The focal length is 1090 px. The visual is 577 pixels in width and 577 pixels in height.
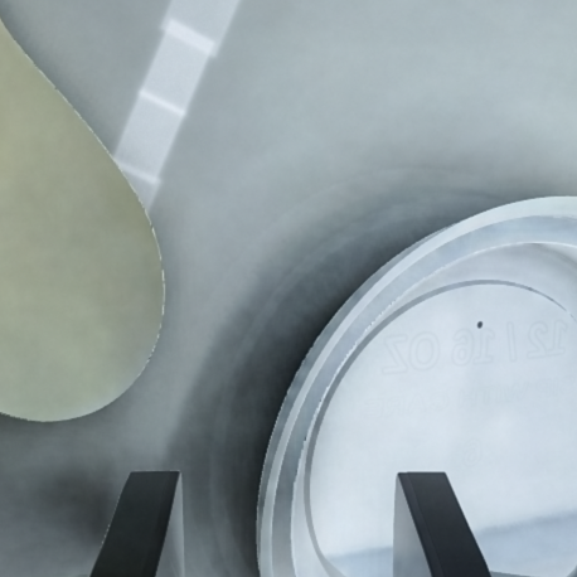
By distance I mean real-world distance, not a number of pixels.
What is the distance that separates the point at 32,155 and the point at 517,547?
10.5 cm

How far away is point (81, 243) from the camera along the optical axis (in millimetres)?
145

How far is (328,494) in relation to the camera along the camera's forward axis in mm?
171

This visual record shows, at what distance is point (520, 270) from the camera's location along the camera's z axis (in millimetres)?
181

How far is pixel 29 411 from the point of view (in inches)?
5.37

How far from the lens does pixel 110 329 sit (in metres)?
0.144

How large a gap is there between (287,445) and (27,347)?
0.130 feet

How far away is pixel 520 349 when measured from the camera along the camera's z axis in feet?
0.598

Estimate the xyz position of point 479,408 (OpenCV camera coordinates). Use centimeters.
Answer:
(3.2, 2.0, 18.0)

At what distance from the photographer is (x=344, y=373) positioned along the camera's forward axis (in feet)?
0.553

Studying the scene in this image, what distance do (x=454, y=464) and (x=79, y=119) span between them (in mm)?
85

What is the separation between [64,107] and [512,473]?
98 mm

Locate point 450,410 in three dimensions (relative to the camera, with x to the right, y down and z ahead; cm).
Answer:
(2.6, 2.0, 17.8)

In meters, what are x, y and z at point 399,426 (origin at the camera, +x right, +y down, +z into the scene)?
(0.018, 0.022, 0.174)

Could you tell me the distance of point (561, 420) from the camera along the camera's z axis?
189 millimetres

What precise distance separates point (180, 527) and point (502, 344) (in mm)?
66

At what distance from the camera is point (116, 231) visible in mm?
145
